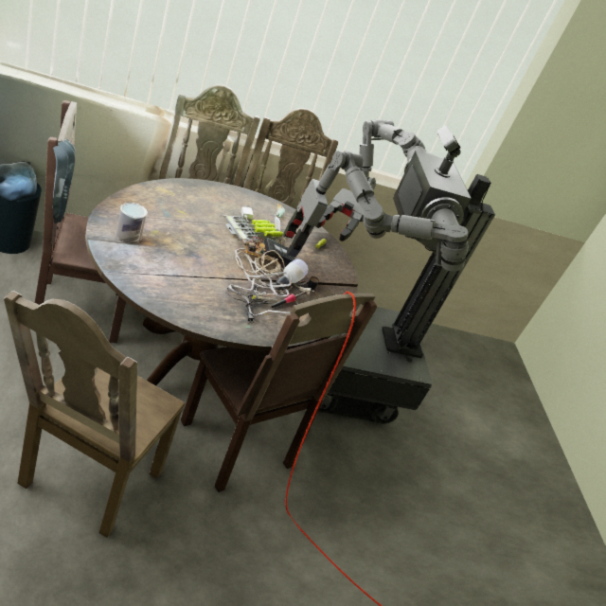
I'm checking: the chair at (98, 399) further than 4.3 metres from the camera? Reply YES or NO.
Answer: NO
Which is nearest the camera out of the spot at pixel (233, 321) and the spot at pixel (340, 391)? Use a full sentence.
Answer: Between the spot at pixel (340, 391) and the spot at pixel (233, 321), the nearer to the camera turns out to be the spot at pixel (233, 321).
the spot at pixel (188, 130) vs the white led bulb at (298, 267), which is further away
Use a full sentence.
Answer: As for the spot at pixel (188, 130) and the white led bulb at (298, 267), the farther away is the spot at pixel (188, 130).
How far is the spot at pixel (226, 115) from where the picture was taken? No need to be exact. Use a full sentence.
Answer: The spot at pixel (226, 115) has a depth from the camera of 3.3 metres.
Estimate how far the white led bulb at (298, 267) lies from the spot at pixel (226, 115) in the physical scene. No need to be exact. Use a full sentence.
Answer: In the real scene, the spot at pixel (226, 115) and the white led bulb at (298, 267) are separated by 1.0 metres, point to point.
